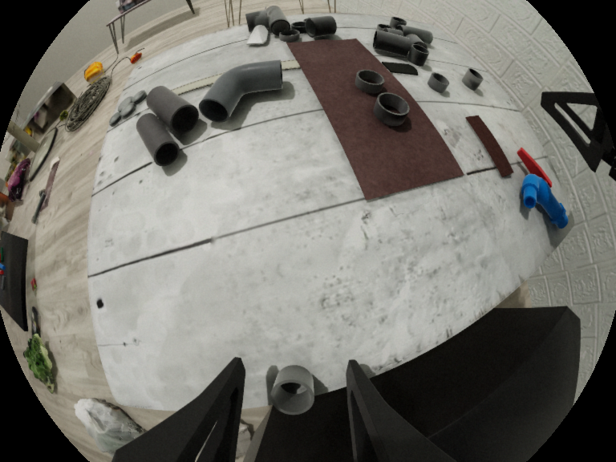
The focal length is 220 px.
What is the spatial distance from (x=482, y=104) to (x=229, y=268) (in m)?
0.340

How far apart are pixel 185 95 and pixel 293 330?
249 mm

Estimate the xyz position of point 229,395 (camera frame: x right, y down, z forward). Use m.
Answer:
(-0.033, 0.069, 0.070)

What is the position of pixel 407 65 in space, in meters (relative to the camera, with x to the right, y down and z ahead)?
(0.122, -0.202, 0.194)

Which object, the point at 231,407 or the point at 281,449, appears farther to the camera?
the point at 281,449

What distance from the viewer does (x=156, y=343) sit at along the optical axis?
0.385 feet

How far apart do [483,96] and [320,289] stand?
0.329 metres

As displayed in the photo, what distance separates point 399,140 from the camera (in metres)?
0.159

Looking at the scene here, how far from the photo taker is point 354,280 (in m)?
0.132

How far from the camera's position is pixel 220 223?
14.2 centimetres

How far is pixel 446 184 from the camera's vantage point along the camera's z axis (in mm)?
151

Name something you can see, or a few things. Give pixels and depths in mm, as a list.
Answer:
- coiled grey cable (102, 92): 594 mm
- blue plastic valve (536, 182): 128 mm
- grey ring coupling (394, 121): 157 mm
- large brown sheet (373, 164): 152 mm
- grey pipe elbow (211, 104): 161 mm
- short grey pipe coupling (294, 400): 102 mm

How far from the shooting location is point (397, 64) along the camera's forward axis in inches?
7.60

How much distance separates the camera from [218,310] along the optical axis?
126 mm

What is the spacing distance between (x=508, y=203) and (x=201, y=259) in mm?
272

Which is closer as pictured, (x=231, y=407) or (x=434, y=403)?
(x=231, y=407)

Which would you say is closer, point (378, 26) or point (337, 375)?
point (337, 375)

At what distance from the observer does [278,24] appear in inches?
8.82
